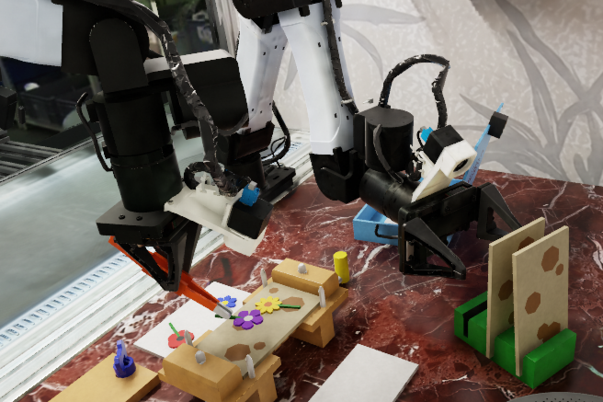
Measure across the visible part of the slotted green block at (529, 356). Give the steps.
Real size ≈ 8.3 cm
Opposite edges: (493, 354), (573, 360)
Size in pixels = √((573 - 493)² + (360 - 354)²) = 80 px
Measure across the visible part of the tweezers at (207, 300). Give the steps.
Real size ≈ 6.1 cm
Opposite edges: (180, 282), (230, 315)
Size in pixels = √((230 - 180)² + (315 - 282)²) = 60 px
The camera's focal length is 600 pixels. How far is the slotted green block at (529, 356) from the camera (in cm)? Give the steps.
Distance from the camera = focal length × real size / size in pixels = 600 × 8.3 / 80 = 62.2 cm
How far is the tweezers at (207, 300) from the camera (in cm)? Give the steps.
Distance from the camera = focal length × real size / size in pixels = 600 × 6.1 / 60 = 61.0 cm
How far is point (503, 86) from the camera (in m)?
1.054
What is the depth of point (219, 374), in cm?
56.7
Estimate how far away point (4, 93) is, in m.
1.219
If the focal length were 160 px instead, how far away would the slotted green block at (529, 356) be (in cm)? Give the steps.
Distance from the camera = focal length × real size / size in pixels = 160 × 8.3 / 80 = 16.6 cm
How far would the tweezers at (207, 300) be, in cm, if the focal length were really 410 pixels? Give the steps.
Distance from the camera = focal length × real size / size in pixels = 410 × 6.1 / 60 = 41.7 cm
